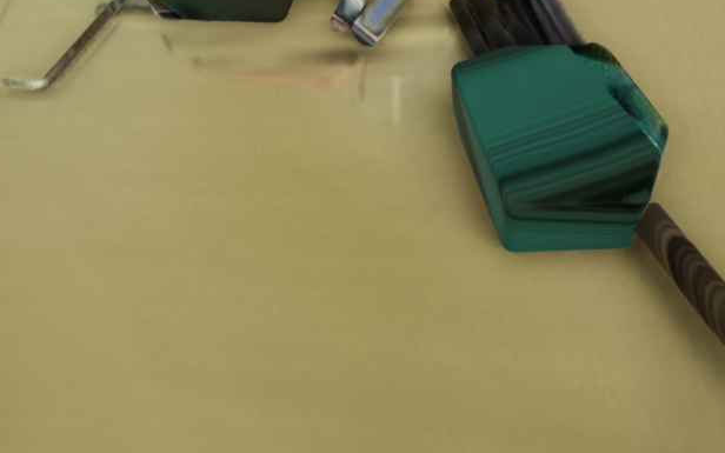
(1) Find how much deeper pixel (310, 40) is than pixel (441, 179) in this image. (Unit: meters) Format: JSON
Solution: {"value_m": 0.050}
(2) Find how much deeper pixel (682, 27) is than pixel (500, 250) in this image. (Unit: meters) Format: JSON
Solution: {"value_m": 0.039}
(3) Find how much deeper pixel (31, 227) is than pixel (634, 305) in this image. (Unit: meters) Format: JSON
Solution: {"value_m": 0.050}
